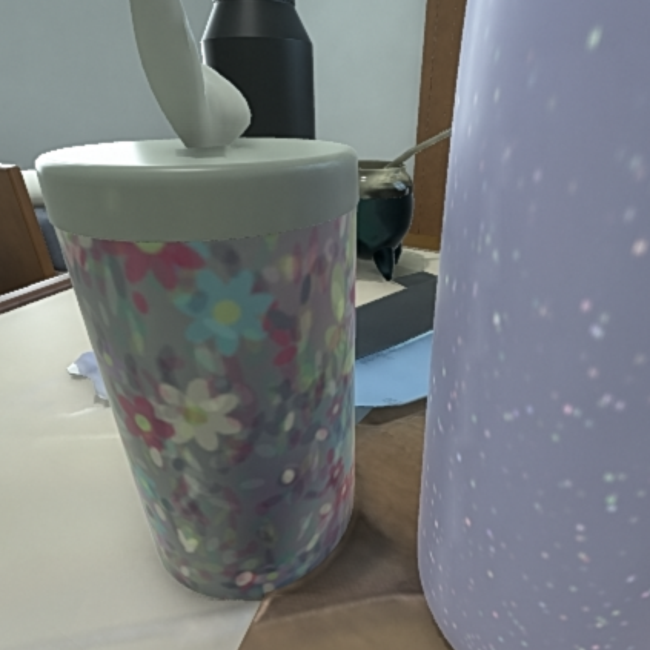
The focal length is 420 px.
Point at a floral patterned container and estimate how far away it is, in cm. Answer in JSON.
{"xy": [237, 323], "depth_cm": 11.3}
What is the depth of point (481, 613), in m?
0.12
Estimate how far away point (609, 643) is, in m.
0.10
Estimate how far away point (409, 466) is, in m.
0.22
